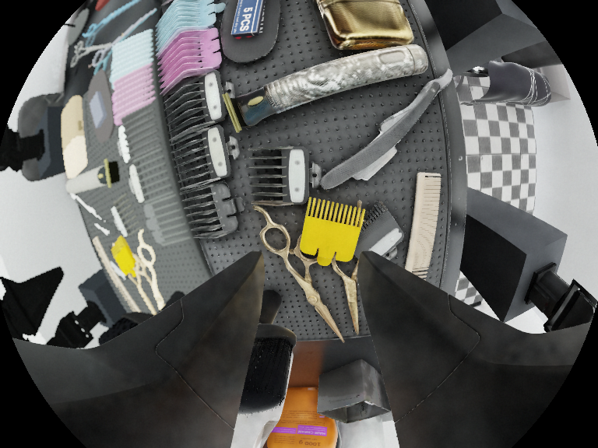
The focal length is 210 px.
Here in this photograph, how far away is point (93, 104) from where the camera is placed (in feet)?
0.272

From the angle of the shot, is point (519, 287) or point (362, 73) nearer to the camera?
point (362, 73)

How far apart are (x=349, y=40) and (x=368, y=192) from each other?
0.407 ft

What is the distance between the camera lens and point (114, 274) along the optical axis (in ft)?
0.340

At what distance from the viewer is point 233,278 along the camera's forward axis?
0.050 m

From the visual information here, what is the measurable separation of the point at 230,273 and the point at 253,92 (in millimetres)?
135

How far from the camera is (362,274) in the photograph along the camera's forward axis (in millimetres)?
67

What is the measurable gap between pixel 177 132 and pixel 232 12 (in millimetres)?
129

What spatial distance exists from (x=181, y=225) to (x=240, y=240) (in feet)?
0.202

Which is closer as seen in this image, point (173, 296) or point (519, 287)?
point (173, 296)

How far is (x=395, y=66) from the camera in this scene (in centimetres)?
10.9

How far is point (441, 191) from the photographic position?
160 millimetres

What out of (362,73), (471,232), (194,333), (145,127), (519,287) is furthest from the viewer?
(471,232)

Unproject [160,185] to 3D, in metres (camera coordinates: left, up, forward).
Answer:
(0.125, 0.035, 0.162)

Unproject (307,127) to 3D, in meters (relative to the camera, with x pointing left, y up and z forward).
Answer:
(-0.007, 0.077, 0.159)

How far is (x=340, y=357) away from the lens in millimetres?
259

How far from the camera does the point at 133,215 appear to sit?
0.425ft
